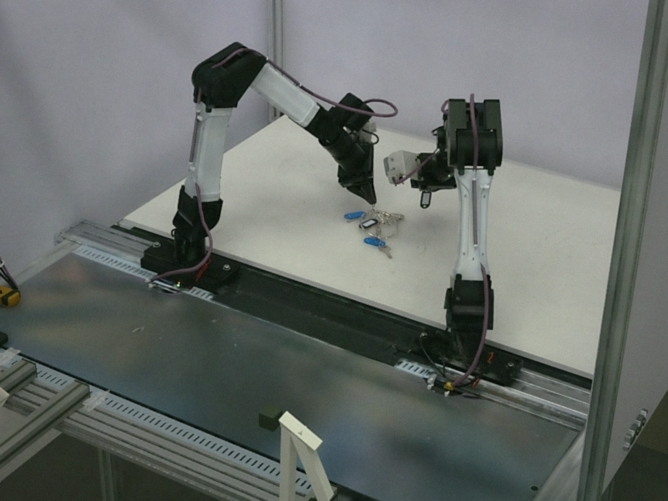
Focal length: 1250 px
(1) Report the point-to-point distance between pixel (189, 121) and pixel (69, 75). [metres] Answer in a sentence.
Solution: The segment joining pixel (189, 121) and pixel (69, 75) has a length of 0.46 meters.
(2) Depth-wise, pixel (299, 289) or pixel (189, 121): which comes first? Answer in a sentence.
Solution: In the depth comparison of pixel (299, 289) and pixel (189, 121), the closer one is pixel (299, 289).
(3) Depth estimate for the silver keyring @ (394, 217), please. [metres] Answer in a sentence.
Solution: The silver keyring @ (394, 217) has a depth from the camera of 2.68 meters.
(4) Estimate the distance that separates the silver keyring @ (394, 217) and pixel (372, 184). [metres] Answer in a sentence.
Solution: Going straight from the silver keyring @ (394, 217) to pixel (372, 184) covers 0.08 meters.
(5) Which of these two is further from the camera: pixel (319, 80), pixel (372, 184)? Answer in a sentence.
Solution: Given pixel (319, 80) and pixel (372, 184), the farther one from the lens is pixel (319, 80).
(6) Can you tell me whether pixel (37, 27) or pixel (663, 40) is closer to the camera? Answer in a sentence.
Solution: Between pixel (37, 27) and pixel (663, 40), the lens is nearest to pixel (663, 40).
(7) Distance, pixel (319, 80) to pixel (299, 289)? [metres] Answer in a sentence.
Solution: The real-world distance between pixel (319, 80) and pixel (299, 289) is approximately 0.84 meters.
